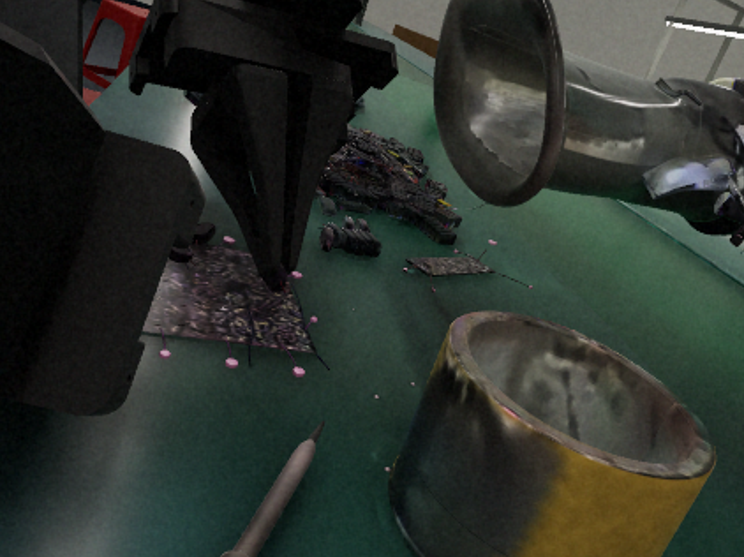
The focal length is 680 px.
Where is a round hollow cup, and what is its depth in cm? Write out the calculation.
Location: (499, 459)
Edges: (416, 412), (671, 540)
Apparent size = sqrt((671 - 416)^2 + (540 - 412)^2) = 285 px
Actual size: about 8.3 cm
Distance = focal length * actual size / apparent size = 680 * 8.3 / 285 = 19.8 cm
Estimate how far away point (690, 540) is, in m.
0.268
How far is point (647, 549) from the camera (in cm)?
19.3
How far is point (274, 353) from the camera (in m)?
0.280
